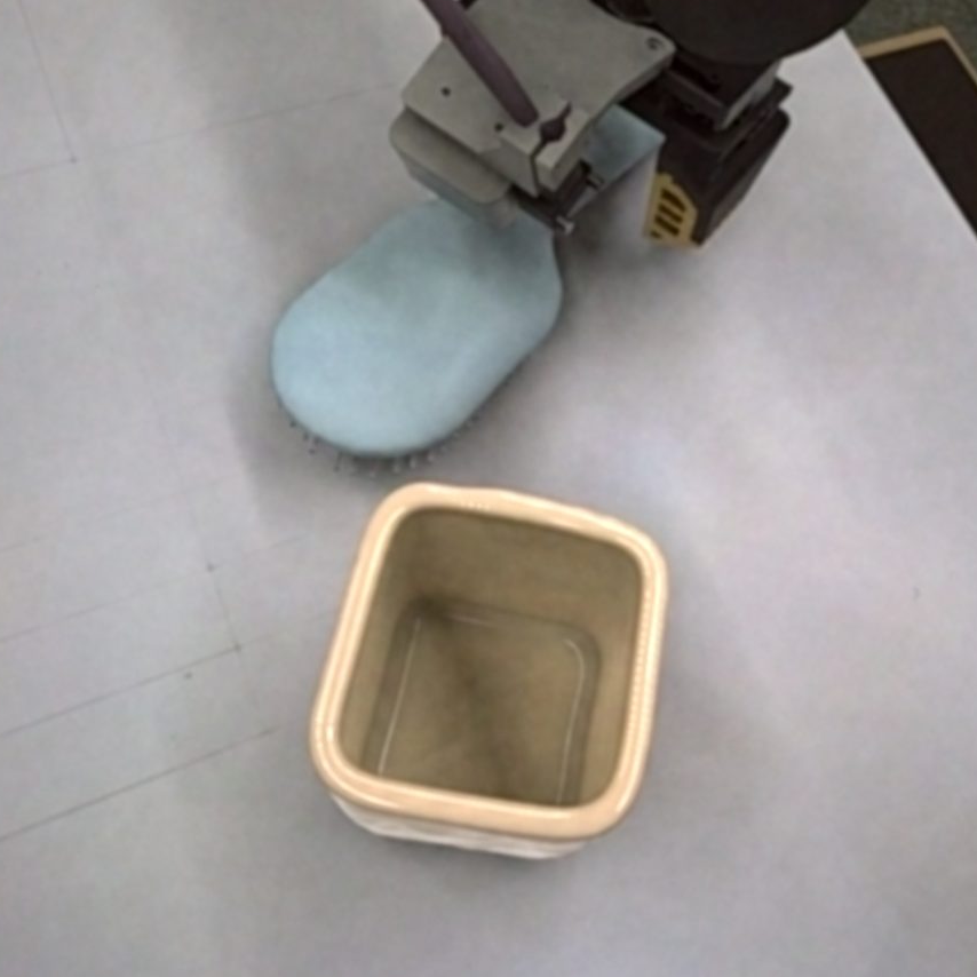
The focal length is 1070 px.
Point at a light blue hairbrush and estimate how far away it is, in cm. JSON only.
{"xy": [386, 357], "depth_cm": 35.3}
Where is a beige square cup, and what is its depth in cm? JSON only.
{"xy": [506, 692], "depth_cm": 35.7}
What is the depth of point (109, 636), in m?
0.349
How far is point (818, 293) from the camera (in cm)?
45.0
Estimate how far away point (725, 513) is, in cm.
40.3
